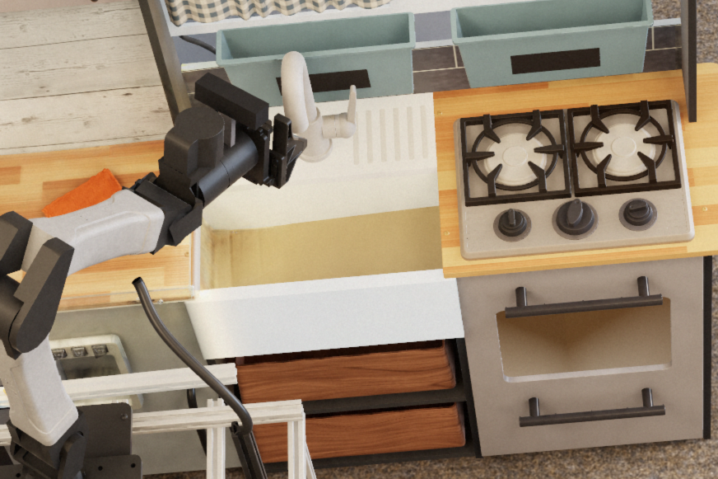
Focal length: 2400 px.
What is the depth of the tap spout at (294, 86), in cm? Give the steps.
Physical size ≈ 9.9 cm
Opposite edges: (287, 53), (304, 131)
Size in pixels = √((304 - 287)² + (131 - 53)²) = 80 px
Distance = focal length · physical size / size in pixels = 2400 · 9.9 / 80 = 297.0 cm
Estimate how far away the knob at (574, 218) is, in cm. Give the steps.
Physical size ≈ 4.7 cm
Opposite edges: (558, 226), (591, 210)
Size in pixels = √((591 - 558)² + (226 - 210)²) = 37 px
Distance = focal length · physical size / size in pixels = 2400 · 4.7 / 37 = 304.9 cm
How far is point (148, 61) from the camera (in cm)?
304.9
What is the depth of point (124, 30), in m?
3.00
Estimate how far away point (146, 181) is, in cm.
278.3
